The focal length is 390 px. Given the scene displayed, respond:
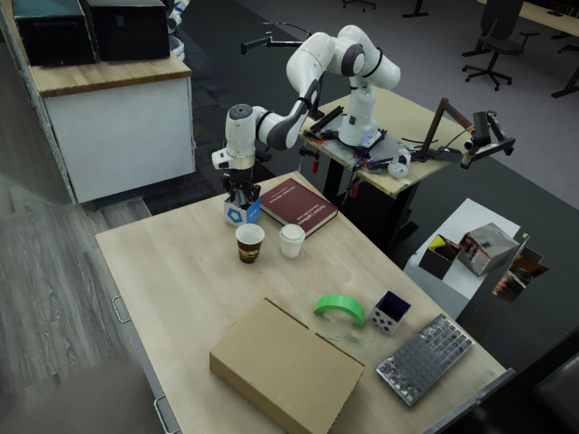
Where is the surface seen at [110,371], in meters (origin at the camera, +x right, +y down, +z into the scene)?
(-0.836, 0.724, 1.808)

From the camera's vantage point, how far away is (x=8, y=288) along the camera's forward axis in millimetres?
2071

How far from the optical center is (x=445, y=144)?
6.525 ft

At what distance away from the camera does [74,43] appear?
2066 millimetres

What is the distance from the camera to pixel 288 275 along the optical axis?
48.45 inches

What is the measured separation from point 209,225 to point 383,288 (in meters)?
0.622

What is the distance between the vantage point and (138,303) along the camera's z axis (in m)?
1.098

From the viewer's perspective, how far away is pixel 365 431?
914 mm

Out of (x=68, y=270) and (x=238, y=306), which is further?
(x=68, y=270)

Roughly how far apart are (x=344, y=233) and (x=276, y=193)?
29.7cm

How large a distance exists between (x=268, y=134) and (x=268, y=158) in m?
0.129

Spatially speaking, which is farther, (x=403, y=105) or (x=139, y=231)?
(x=403, y=105)

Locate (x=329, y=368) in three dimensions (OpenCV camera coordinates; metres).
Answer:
(0.097, 0.364, 0.928)

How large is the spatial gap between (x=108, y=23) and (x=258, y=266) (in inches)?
67.52

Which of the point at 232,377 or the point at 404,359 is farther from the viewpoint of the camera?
the point at 404,359

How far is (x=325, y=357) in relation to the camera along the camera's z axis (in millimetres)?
948

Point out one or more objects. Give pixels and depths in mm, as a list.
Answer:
- dark brown paper cup (252, 237): 1260 mm
- brown cardboard box (289, 395): 869 mm
- maroon book (306, 210): 1410 mm

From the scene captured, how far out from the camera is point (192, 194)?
2.787 metres
